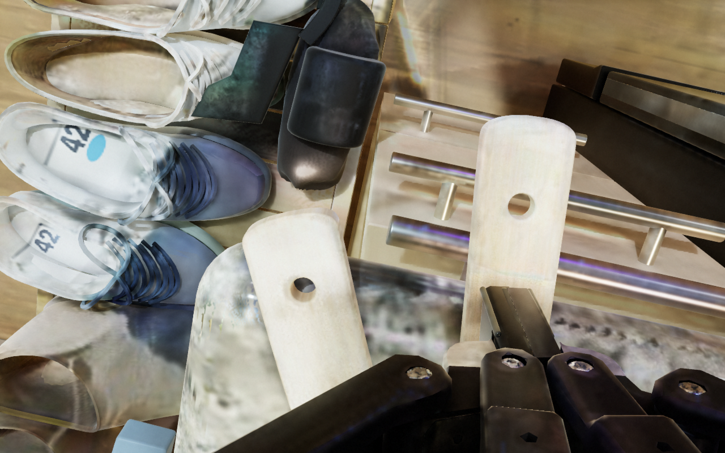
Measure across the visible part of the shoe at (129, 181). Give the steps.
True size: about 9.1 cm
Edges: (123, 225), (139, 125)
Size in the image = sqrt((139 - 123)^2 + (225 - 125)^2) = 101 px
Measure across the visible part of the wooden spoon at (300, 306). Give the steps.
True size: about 2.7 cm
Edges: (262, 318), (355, 291)
Size in the image = sqrt((355 - 262)^2 + (318 - 291)^2) = 97 px
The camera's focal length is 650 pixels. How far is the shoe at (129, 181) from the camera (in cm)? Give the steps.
Distance = focal length * true size / size in the image = 650 * 9.1 / 101 = 58.6 cm
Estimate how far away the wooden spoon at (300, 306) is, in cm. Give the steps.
Distance = focal length * true size / size in the image = 650 * 2.7 / 97 = 18.1 cm
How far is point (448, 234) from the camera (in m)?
0.252
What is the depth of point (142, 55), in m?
0.550
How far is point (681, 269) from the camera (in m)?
0.397
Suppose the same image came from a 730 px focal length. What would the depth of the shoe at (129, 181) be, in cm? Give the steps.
Distance = focal length * true size / size in the image = 730 * 9.1 / 101 = 65.8 cm
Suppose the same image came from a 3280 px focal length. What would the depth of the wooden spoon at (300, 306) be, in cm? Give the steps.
Distance = focal length * true size / size in the image = 3280 * 2.7 / 97 = 91.3 cm
